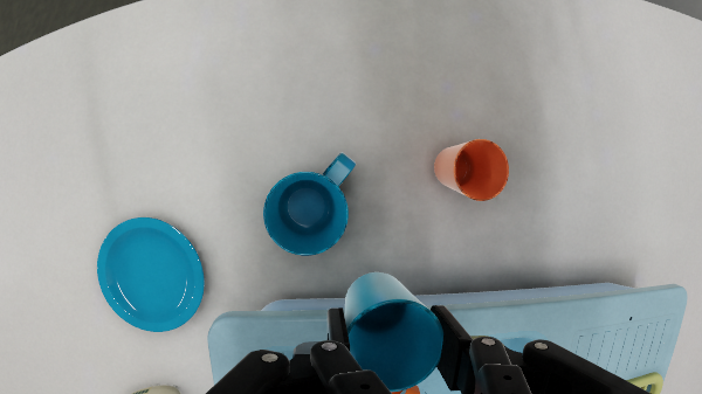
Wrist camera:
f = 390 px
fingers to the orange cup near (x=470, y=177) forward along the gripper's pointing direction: 135 mm
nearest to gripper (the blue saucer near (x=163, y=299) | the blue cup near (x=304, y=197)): the blue cup
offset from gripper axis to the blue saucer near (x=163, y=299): 158 mm left, 40 mm down
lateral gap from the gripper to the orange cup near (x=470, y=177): 92 mm right
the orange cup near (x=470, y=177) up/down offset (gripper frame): 60 mm up
